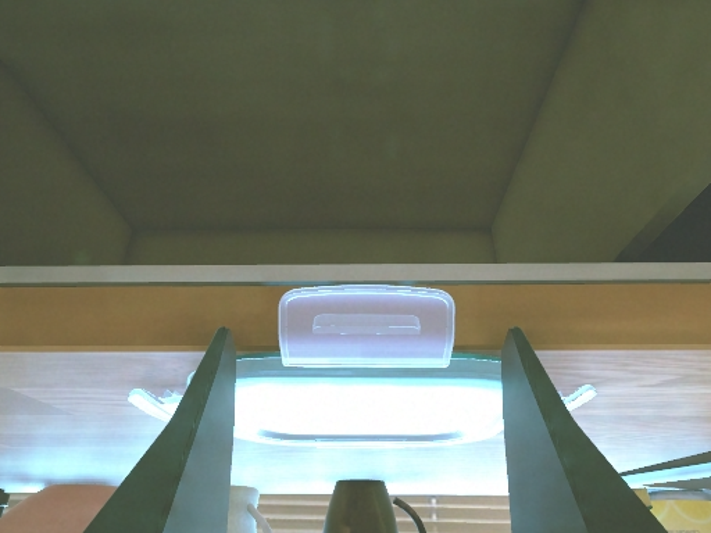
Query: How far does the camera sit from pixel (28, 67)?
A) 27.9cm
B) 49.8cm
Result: A
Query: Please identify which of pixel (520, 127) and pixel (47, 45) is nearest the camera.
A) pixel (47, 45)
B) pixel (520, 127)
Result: A
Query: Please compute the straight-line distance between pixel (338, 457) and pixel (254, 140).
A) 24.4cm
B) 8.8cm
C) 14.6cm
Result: A
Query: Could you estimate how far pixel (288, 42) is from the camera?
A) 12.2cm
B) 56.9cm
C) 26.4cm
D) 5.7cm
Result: C
